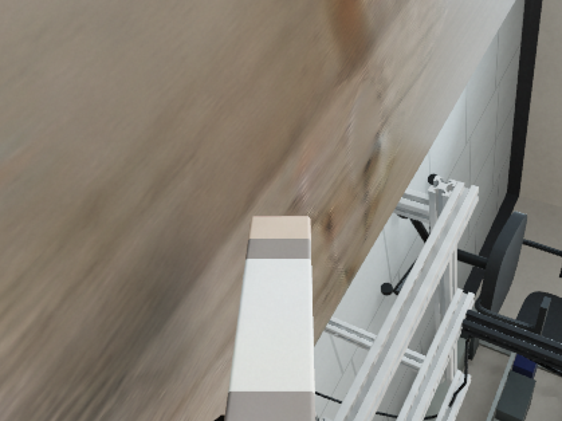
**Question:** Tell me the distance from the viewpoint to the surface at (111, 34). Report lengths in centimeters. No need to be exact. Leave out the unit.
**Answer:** 13

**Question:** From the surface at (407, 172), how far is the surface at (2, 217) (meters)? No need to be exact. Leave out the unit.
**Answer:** 0.24

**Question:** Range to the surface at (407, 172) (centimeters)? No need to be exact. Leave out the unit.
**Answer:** 32

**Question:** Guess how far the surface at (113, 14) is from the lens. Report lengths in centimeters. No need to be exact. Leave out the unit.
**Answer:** 13

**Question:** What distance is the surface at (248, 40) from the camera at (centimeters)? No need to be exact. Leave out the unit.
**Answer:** 17

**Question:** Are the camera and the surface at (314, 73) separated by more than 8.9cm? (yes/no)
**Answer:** Yes.

